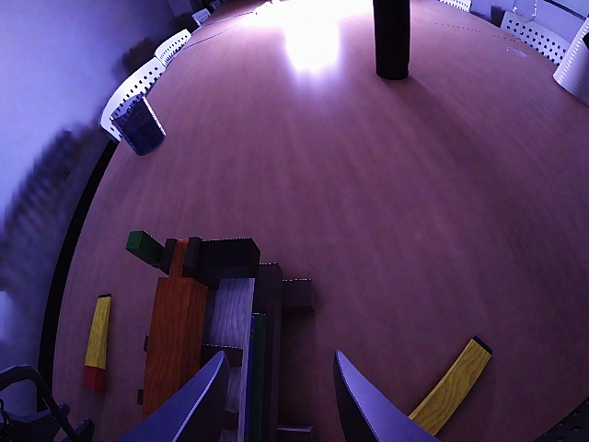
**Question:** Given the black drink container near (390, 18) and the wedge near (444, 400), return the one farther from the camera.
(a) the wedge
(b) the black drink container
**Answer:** b

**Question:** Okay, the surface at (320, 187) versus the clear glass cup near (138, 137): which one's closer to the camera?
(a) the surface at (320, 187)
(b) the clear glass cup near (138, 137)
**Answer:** a

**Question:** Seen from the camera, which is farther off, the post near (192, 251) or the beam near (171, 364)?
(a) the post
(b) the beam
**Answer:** a

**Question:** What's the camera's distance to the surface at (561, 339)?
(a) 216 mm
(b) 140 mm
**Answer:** b

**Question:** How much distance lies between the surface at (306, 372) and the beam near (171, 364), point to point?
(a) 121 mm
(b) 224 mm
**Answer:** a

